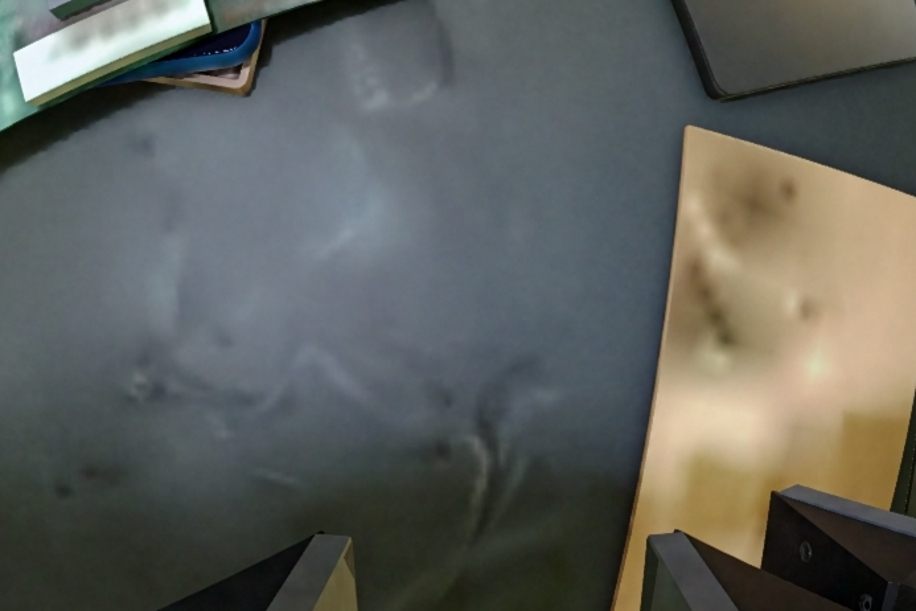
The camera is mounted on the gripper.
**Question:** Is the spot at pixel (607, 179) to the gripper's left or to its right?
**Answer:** Right

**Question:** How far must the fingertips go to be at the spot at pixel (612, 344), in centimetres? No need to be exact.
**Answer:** 9 cm

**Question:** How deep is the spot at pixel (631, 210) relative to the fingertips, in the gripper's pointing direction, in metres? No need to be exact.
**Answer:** 0.08 m

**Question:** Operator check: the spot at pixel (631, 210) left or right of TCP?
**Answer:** Right

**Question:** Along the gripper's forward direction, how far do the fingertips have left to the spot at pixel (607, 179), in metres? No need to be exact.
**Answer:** 0.07 m

